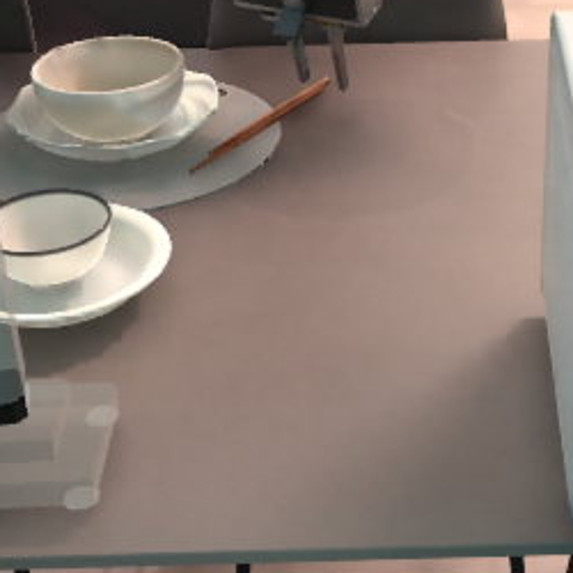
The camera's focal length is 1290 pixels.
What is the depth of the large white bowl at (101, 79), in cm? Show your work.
Physical size: about 14.8 cm
Edges: (34, 91), (180, 91)
Size in pixels = 180 - 34 = 146 px
Distance = focal length * physical size / size in pixels = 1290 * 14.8 / 146 = 130.8 cm
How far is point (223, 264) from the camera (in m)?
1.181
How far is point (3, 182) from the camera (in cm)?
132.3
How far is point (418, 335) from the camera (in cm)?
107.5
